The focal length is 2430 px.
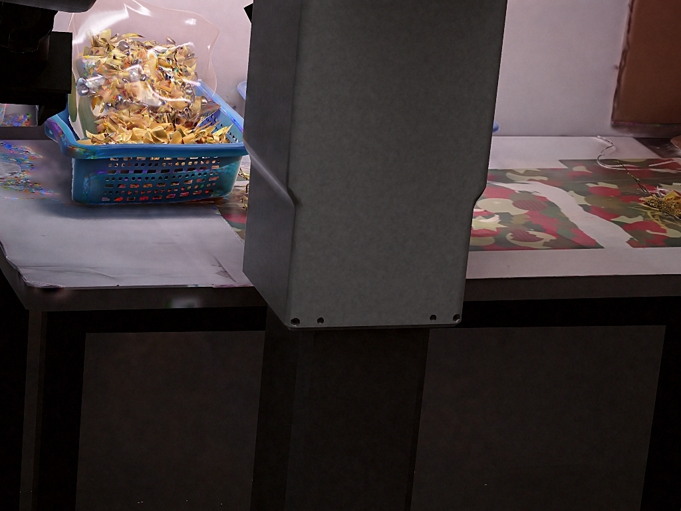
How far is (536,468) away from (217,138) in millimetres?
781

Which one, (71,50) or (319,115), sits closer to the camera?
(319,115)

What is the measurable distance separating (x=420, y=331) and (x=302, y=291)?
0.130m

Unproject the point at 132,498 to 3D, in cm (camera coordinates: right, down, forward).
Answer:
(-25.6, 29.8, 299.4)

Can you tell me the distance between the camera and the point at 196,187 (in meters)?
2.600

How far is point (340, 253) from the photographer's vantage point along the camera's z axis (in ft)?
6.928

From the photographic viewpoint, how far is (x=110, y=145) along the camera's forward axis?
8.309ft

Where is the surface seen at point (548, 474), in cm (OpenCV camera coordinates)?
(27.1, 28.5, 317.0)

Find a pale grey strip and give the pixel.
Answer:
(580, 265)

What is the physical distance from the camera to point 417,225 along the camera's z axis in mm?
2125

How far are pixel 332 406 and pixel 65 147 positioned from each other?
0.524 metres

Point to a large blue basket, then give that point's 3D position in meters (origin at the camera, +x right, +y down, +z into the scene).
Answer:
(82, 156), at (-0.269, -0.103, 2.531)

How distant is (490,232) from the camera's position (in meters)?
2.604

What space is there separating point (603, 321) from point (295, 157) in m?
0.642

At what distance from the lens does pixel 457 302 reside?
216.2 centimetres

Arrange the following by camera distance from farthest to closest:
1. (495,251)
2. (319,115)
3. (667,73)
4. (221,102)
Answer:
(667,73)
(221,102)
(495,251)
(319,115)

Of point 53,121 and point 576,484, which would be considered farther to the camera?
point 576,484

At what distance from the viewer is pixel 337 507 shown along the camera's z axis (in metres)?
2.215

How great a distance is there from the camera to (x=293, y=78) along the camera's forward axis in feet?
6.744
